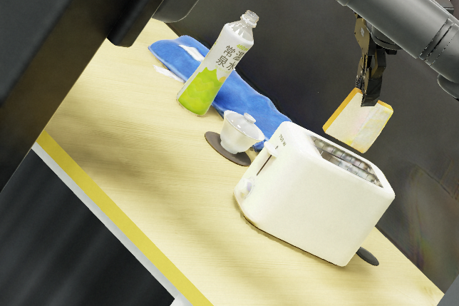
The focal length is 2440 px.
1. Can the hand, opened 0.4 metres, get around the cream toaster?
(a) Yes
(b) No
(a)
